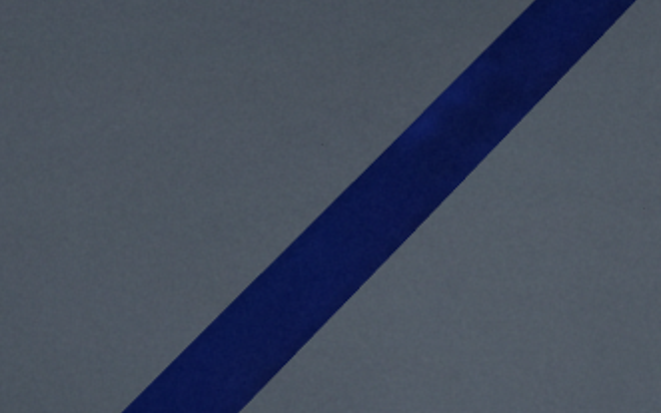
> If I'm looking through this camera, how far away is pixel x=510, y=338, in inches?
Estimated at 13.0 inches.
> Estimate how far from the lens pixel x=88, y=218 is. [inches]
14.3 inches.
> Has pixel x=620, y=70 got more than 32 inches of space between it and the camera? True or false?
false
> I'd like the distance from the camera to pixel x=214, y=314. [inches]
Pixel x=214, y=314 sits about 13.5 inches away.
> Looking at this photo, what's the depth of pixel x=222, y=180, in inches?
It's 14.4 inches away.
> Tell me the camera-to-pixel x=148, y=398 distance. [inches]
Around 13.1 inches.
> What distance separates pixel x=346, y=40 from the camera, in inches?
It's roughly 15.2 inches from the lens.
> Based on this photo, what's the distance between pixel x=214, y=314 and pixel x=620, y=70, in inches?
Estimated: 5.4 inches.
